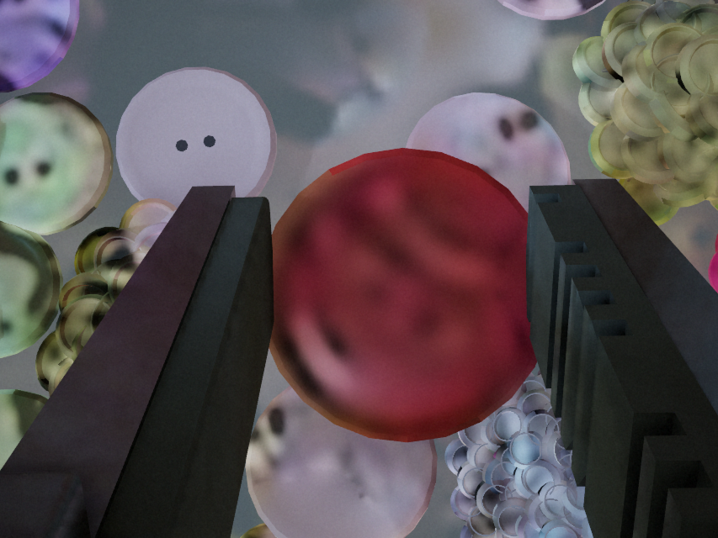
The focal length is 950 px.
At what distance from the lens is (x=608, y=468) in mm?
52

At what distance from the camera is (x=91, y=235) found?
128mm

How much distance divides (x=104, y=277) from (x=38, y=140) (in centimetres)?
2.7

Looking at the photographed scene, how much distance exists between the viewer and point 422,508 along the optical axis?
12.4 centimetres

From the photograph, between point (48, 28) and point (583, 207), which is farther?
point (48, 28)

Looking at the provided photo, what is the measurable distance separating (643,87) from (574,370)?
76mm

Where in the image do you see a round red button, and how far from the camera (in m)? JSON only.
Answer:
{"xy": [385, 265], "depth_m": 0.082}

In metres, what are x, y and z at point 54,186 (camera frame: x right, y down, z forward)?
(-0.043, -0.012, 0.136)

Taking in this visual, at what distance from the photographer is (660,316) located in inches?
2.23

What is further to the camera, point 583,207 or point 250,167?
point 250,167

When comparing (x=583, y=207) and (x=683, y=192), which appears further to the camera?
(x=683, y=192)

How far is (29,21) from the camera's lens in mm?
138

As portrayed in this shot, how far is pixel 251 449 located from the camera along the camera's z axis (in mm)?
127

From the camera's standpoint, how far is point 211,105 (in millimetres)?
137

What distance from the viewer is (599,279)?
2.41 inches

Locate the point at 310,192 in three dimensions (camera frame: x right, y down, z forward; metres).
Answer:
(-0.004, -0.006, 0.081)

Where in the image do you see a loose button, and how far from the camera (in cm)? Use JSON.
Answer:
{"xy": [69, 150], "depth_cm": 13.6}

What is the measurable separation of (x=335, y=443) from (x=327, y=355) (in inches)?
1.93
